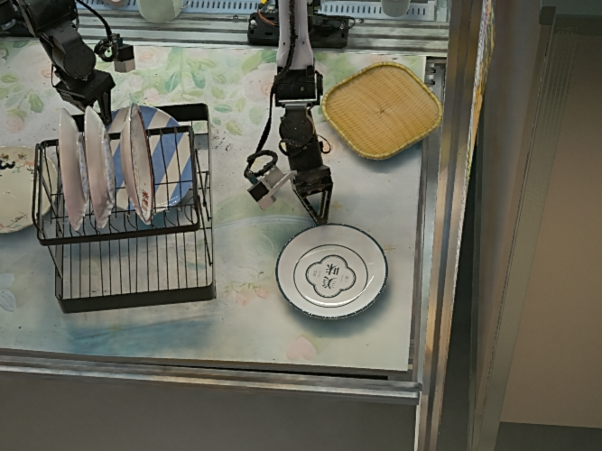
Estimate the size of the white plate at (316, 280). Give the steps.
Real span ~ 20.0 cm
Opposite edges: (275, 271), (388, 271)
Span in the image = 388 - 275 = 113 px
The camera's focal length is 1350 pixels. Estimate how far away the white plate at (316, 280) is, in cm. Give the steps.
Depth = focal length * real span / span in the image = 1350 * 20.0 / 113 = 238.9 cm
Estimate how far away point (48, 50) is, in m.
2.308
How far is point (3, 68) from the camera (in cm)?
270.1
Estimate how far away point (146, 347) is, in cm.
236.5
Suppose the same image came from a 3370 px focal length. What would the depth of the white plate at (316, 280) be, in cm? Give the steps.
Depth = focal length * real span / span in the image = 3370 * 20.0 / 113 = 596.5 cm
